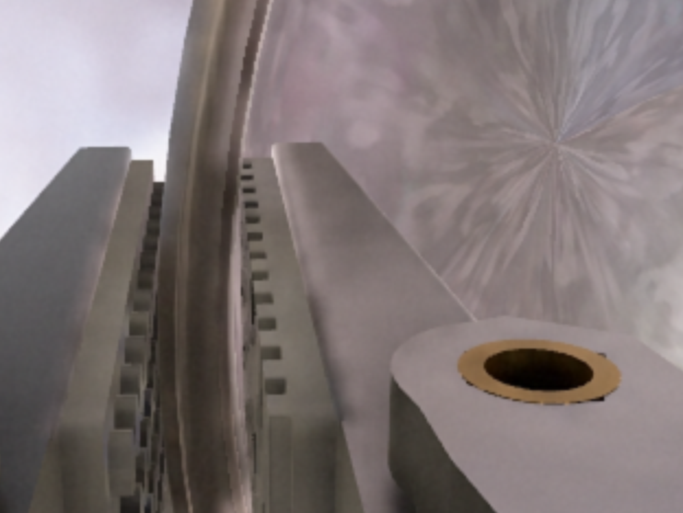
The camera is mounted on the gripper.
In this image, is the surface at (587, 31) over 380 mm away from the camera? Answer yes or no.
No
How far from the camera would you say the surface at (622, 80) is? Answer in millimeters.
173 mm
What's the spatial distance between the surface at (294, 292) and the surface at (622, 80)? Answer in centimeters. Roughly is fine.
12 cm
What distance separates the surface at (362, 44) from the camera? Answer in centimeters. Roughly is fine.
14 cm
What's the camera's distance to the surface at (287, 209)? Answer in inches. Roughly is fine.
3 in
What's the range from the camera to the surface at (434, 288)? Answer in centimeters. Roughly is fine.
7 cm
